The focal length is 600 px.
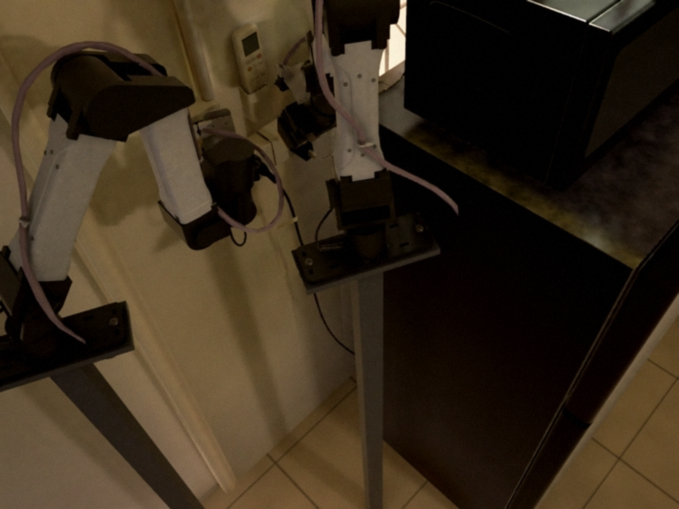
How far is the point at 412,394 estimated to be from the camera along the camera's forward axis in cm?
157.5

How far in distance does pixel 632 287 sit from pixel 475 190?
25.9 cm

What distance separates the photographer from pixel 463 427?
1463 mm

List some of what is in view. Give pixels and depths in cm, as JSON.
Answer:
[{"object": "dark brown panel", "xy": [599, 379], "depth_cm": 96.6}, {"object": "white air conditioner remote", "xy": [243, 36], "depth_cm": 97.1}]

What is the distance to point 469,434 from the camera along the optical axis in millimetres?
1463

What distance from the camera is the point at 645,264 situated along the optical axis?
786 mm

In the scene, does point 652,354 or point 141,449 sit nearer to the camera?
point 141,449

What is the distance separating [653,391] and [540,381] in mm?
1265

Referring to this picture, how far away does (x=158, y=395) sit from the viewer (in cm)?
145.2

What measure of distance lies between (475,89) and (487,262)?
299 mm

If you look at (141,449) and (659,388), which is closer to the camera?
(141,449)

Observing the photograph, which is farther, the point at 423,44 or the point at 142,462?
the point at 142,462

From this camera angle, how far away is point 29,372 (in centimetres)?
79.1

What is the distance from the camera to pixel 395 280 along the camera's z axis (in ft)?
4.173

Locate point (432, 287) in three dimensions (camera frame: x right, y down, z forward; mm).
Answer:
(182, 66, 1179)

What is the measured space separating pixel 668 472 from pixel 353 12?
1.926m

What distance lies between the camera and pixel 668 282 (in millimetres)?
761

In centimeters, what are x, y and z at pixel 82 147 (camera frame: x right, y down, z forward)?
(-27.6, -11.5, 64.3)
